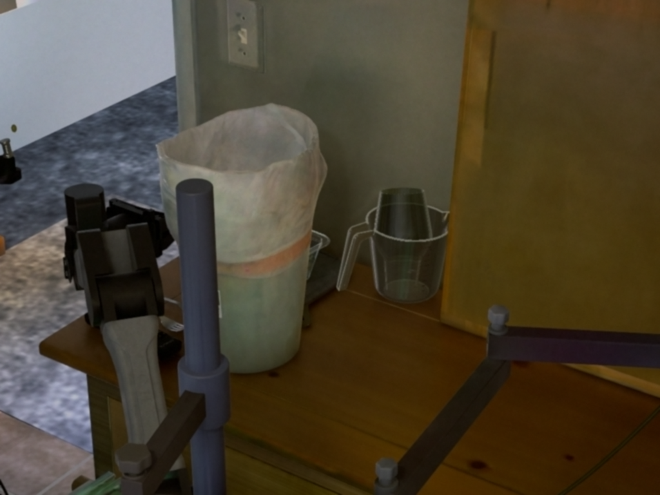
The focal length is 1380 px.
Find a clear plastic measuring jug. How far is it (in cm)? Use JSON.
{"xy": [419, 268], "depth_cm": 209.1}
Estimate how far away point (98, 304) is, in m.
1.688
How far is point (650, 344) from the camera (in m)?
1.185
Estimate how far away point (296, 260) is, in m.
1.900
